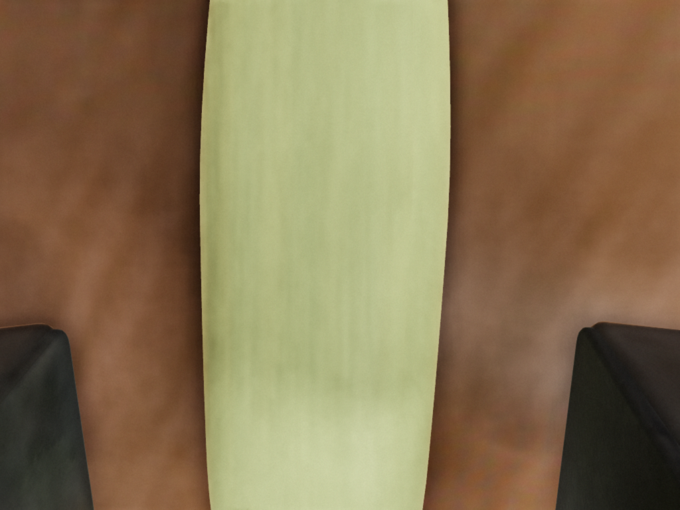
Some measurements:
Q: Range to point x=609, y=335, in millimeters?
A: Depth: 63 mm.
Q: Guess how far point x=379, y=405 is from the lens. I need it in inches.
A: 2.4 in or so.
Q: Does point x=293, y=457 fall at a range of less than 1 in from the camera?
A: no
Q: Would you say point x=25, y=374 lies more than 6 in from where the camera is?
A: no
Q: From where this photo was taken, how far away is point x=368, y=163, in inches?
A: About 2.1 in.
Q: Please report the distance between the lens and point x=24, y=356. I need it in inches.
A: 2.4 in, roughly.
